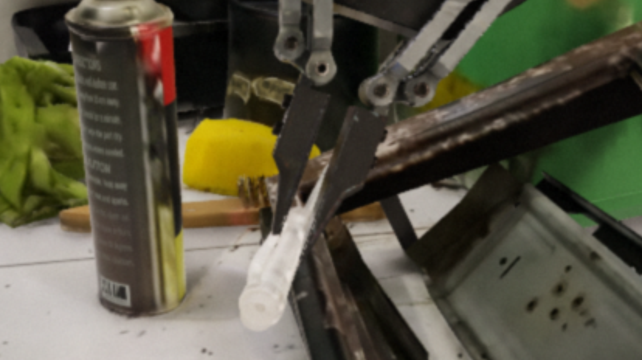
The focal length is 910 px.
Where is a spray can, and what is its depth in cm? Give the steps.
Position in the image: (149, 270)
Edge pixels: (82, 140), (178, 129)
Span in pixels = sqrt((178 - 82)^2 + (140 - 129)^2) = 97 px
Actual span: about 6.2 cm
Distance = focal length * actual span / span in pixels = 910 * 6.2 / 97 = 58.2 cm
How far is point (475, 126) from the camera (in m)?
0.585
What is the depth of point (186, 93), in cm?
93.1
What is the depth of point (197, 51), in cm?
91.3
